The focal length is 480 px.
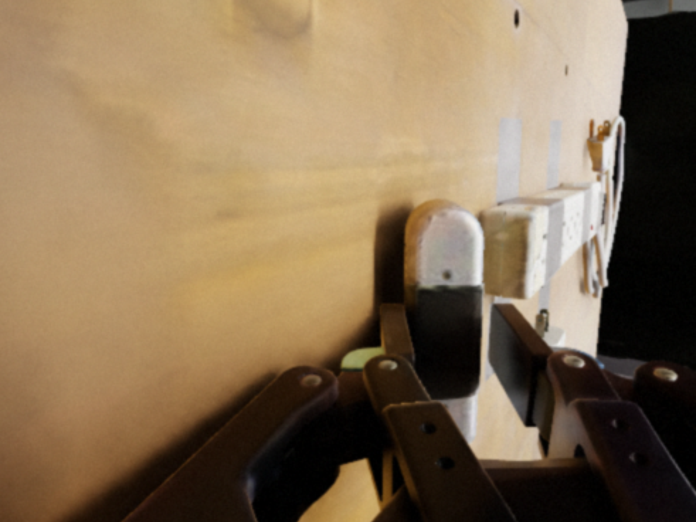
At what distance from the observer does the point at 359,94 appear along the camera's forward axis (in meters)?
0.135

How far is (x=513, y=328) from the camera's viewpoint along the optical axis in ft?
0.449

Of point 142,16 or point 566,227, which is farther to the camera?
point 566,227

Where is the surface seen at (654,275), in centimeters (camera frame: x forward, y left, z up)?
(86.3, -56.4, -2.7)

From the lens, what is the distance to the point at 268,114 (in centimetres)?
10.6

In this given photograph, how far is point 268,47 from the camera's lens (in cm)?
10.3

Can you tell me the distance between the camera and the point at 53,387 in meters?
0.074

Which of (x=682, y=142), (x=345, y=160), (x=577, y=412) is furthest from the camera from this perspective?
(x=682, y=142)

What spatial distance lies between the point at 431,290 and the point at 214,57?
0.089 metres

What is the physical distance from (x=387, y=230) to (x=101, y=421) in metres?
0.101

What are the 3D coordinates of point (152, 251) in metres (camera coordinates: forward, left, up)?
(0.085, 0.035, 0.002)

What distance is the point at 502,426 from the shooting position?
32.3 cm

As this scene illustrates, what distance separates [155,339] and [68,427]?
1.9 centimetres

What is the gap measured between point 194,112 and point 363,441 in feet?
0.264

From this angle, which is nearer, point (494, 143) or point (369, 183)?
point (369, 183)

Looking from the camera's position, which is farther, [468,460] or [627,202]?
[627,202]

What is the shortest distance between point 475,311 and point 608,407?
0.059 metres

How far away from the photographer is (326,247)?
0.425ft

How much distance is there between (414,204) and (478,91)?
0.080 m

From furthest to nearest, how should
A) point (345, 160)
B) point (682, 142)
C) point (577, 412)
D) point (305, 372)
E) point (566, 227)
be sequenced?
point (682, 142) > point (566, 227) > point (345, 160) > point (305, 372) > point (577, 412)

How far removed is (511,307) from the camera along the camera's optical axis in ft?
0.498

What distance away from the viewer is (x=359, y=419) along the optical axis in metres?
0.110

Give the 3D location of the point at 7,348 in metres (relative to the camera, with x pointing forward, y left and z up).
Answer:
(0.068, 0.048, -0.012)
